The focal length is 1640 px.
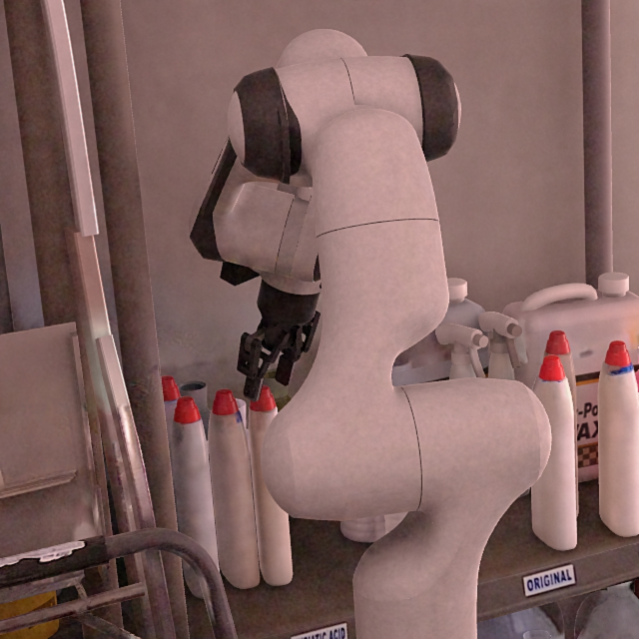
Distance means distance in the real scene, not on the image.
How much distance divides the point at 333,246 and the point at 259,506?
31.65 inches

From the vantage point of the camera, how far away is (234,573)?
217.1 cm

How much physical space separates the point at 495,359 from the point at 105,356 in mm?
752

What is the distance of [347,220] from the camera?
1.41 meters

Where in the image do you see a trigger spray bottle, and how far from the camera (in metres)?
(503, 336), 2.339 metres

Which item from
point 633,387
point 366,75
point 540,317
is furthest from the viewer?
point 540,317

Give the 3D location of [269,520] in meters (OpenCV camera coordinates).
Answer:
(-0.066, 0.264, 2.146)

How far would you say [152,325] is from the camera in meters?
1.89

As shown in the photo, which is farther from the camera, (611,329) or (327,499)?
(611,329)

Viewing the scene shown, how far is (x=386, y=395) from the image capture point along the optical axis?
139.5 cm

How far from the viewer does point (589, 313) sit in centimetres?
234.8

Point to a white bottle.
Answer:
[225,452]

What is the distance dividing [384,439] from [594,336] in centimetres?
103.4

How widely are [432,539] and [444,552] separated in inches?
0.65

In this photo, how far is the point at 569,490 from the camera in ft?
7.20

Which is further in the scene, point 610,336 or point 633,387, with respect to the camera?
point 610,336

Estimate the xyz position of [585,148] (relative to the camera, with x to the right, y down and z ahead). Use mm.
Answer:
(404, -260, 2490)

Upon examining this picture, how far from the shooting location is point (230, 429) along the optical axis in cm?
211.6

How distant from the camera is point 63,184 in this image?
5.849ft
